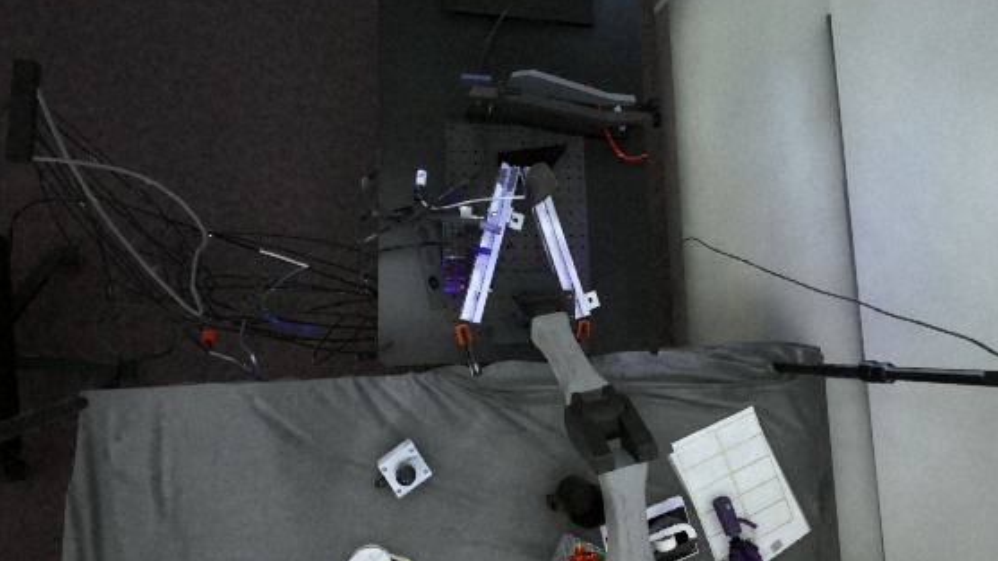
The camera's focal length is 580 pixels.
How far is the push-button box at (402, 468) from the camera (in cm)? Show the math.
True size ≈ 10.3 cm
Edge pixels: (376, 487), (420, 456)
Apparent size = √((420 − 376)² + (487 − 456)²) = 54 px
Distance = focal length × true size / apparent size = 580 × 10.3 / 54 = 110.6 cm
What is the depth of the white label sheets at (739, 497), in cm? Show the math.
True size ≈ 26.9 cm
Edge pixels: (711, 424), (756, 541)
Apparent size = √((756 − 711)² + (541 − 424)²) = 125 px
Distance = focal length × true size / apparent size = 580 × 26.9 / 125 = 124.8 cm
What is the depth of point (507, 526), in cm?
116.8
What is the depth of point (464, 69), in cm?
126.8
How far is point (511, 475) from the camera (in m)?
1.181
